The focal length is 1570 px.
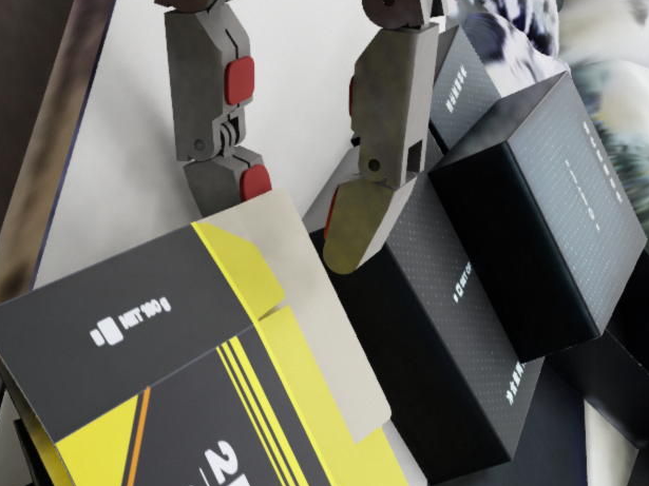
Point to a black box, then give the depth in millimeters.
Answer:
(555,279), 899 millimeters

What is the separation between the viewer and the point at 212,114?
0.750 m

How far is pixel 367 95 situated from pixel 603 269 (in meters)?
0.286

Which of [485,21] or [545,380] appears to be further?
[485,21]

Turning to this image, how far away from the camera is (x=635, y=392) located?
3.733 feet

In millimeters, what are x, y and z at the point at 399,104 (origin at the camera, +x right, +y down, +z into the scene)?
(34, -63, 713)

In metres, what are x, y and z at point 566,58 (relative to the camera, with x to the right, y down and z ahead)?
(0.213, -0.163, 1.374)

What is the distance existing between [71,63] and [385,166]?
16.5 cm

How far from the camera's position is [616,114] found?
133.8 centimetres

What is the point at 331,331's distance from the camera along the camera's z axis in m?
0.772

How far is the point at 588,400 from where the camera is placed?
3.760 feet

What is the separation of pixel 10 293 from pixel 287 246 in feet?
0.522

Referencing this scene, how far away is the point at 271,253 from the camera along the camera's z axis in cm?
75.6

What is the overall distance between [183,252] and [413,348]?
0.201 metres

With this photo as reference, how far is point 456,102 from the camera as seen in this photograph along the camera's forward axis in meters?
0.985

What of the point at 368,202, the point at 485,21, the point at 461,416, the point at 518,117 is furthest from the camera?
the point at 485,21

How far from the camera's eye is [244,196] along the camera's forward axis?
75.9 centimetres

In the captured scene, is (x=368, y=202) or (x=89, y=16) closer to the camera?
(x=368, y=202)
